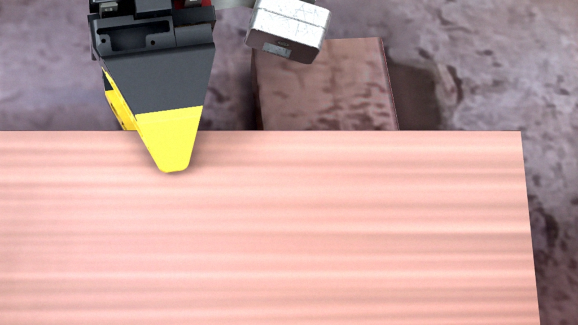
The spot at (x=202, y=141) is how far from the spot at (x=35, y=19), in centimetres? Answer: 20.8 cm.
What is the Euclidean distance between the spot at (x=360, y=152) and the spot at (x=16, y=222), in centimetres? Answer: 18.9 cm.
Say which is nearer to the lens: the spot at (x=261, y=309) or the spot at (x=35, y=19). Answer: The spot at (x=261, y=309).
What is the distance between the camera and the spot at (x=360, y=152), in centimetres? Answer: 75.7 cm.
